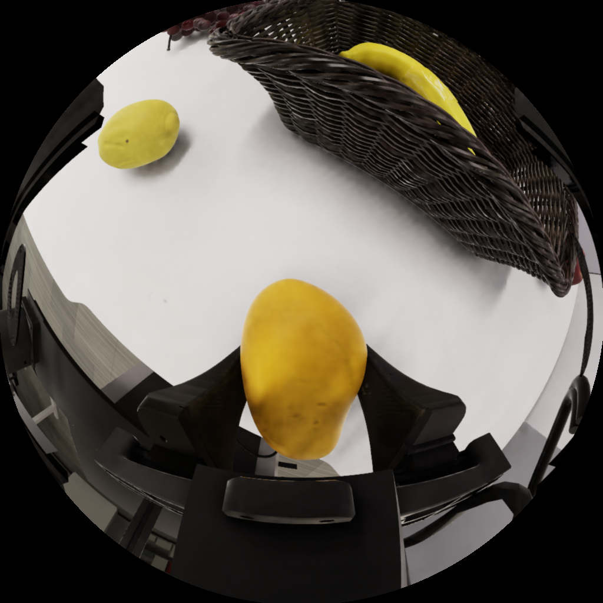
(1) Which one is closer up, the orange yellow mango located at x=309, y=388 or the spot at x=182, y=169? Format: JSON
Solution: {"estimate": "orange yellow mango located at x=309, y=388"}
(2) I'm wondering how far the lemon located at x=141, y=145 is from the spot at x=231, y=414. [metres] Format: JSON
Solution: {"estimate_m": 0.19}
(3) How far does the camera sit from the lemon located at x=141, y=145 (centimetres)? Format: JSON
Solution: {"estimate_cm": 9}
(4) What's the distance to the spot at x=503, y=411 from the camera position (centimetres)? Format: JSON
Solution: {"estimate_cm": 19}
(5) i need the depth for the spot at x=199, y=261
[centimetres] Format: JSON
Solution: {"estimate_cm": 15}
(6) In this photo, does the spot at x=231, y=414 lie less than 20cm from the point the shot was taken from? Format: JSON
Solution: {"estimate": true}
